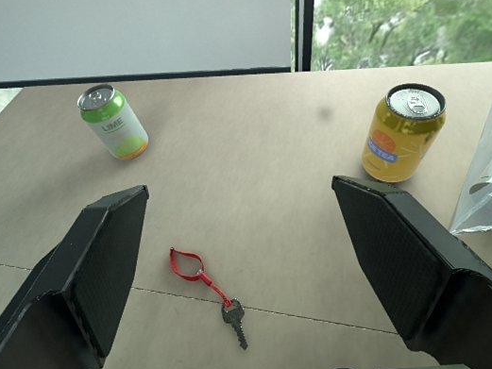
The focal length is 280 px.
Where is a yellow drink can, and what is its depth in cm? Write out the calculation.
Pixel: (390, 137)
Edges: (373, 176), (427, 85)
Size in pixels = sqrt((427 - 373)^2 + (176 - 85)^2) = 106 px
True size: about 11.7 cm
Depth = focal length * true size / size in pixels = 280 * 11.7 / 106 = 30.9 cm
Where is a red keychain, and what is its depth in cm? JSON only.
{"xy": [235, 313], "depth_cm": 30.1}
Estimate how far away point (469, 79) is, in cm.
44.0
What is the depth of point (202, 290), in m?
0.32
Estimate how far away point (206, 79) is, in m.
0.56
